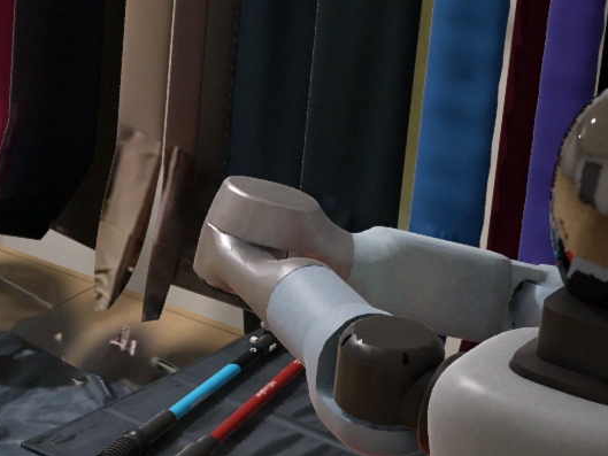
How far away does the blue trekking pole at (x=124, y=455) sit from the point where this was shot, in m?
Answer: 3.44
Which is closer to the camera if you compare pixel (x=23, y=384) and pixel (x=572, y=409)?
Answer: pixel (x=572, y=409)
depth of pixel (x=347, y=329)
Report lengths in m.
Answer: 2.79
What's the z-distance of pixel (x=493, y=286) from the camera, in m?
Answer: 3.14
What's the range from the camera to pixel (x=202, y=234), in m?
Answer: 3.07
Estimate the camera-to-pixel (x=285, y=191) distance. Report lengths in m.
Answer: 3.09
